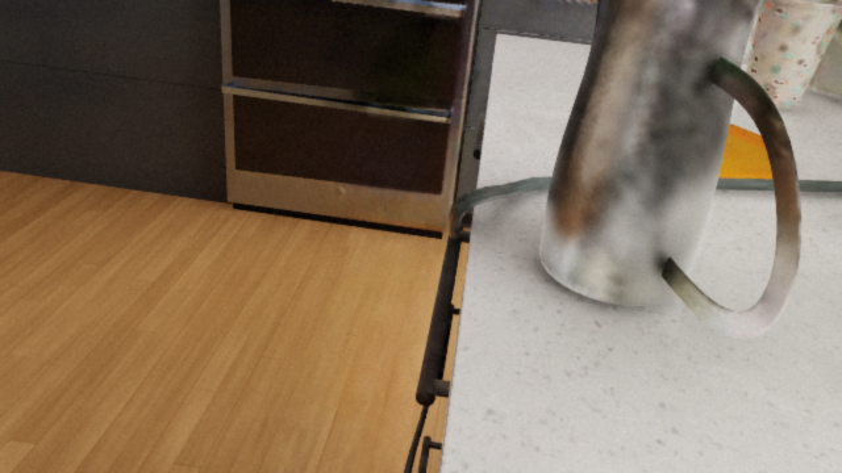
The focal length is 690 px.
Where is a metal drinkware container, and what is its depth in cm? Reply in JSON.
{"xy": [665, 104], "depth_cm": 30.9}
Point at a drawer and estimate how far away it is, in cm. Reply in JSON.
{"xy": [440, 310], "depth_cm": 48.0}
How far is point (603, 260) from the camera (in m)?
0.34
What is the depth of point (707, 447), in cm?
27.1
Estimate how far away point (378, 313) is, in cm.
193.1
